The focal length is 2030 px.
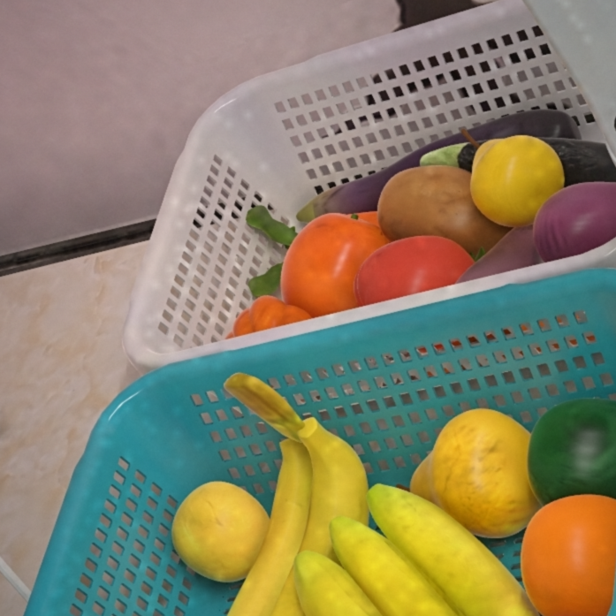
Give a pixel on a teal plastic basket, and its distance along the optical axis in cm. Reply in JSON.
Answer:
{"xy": [155, 429], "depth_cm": 118.9}

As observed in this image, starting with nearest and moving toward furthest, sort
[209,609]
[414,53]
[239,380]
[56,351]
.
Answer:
1. [239,380]
2. [209,609]
3. [414,53]
4. [56,351]

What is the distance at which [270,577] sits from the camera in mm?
1129

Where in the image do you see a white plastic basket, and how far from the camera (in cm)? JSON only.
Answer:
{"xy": [249, 147], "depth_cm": 137.1}

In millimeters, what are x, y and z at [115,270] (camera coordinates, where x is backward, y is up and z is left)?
(-1483, 27, 141)

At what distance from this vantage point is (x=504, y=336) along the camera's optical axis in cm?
109.1

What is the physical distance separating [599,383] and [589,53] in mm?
214

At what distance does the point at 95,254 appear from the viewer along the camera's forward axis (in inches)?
59.50

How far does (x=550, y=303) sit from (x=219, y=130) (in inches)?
14.31

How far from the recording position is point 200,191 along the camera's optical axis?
1324mm

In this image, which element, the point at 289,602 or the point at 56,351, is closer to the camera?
the point at 289,602

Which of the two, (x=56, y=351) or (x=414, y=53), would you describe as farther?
(x=56, y=351)

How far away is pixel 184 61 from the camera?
4.824 feet

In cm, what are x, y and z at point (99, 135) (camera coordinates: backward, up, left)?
(-154.4, 13.1, 15.9)

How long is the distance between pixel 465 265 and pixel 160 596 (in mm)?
269

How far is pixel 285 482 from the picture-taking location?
3.784 feet

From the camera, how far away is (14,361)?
1.464m

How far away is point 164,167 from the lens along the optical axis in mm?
1554

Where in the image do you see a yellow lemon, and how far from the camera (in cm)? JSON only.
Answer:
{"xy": [212, 532], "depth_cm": 114.4}

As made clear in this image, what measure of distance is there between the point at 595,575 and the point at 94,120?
684mm
